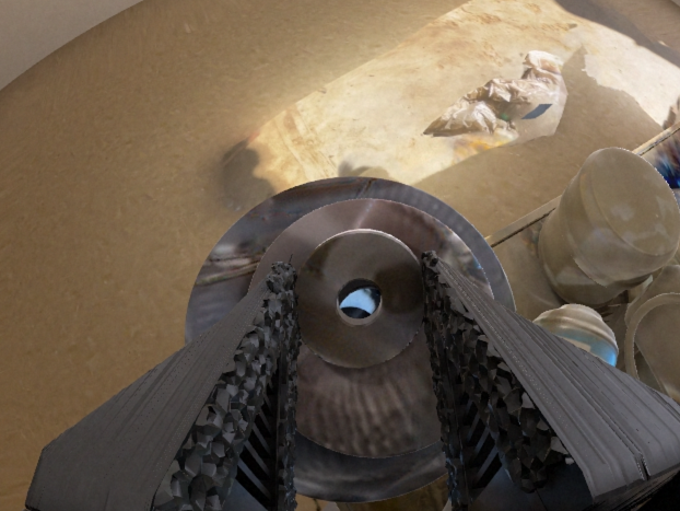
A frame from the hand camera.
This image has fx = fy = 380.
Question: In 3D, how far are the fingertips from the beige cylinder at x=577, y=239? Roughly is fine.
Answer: 17 centimeters

